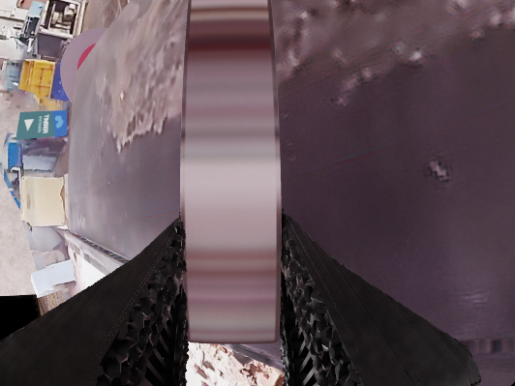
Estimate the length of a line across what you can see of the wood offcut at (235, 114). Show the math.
Real size ≈ 2.9 cm
Endpoints: (181, 114), (278, 114)
Apparent size = 278 − 181 = 97 px
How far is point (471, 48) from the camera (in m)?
0.069
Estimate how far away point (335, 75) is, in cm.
10.8
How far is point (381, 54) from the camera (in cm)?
9.4
